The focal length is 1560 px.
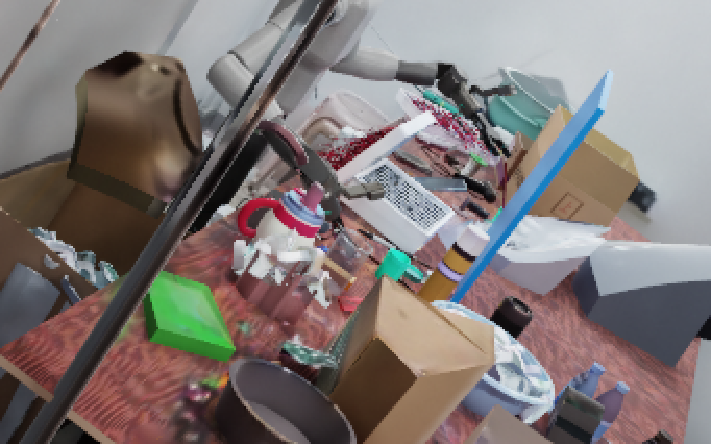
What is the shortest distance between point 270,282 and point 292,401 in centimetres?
53.0

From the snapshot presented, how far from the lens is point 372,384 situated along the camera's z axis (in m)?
2.80

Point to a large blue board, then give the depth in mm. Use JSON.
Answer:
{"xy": [509, 222], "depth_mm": 3883}

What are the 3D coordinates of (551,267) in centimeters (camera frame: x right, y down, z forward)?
(54.9, 12.9, 439.3)

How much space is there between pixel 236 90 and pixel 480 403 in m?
0.90

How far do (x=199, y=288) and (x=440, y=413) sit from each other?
1.742 ft

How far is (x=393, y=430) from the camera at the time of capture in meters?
2.87

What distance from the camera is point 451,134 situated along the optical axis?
515.3 cm

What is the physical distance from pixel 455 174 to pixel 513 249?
1.462 ft

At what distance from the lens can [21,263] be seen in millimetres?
3376

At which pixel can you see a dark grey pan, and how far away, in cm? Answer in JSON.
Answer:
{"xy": [288, 424], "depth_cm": 282.1}

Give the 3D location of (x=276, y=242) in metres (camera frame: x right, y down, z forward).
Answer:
(-0.163, 0.043, 3.213)

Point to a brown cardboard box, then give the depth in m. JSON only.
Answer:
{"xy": [420, 372], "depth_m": 2.752}

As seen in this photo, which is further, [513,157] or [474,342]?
[513,157]

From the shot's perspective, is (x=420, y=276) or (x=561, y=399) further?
(x=420, y=276)

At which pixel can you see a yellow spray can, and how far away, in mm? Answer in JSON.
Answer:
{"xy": [440, 290], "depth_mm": 3732}

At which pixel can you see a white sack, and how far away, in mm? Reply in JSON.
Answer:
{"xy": [561, 249], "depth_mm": 4515}

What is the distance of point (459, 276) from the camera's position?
3725 millimetres

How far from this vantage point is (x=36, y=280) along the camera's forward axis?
131.88 inches

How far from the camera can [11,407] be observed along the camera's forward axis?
11.326 feet

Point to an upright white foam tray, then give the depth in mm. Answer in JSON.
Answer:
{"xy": [376, 151], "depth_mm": 4088}

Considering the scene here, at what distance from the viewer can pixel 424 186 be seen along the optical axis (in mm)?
4537

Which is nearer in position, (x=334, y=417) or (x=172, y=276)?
(x=334, y=417)
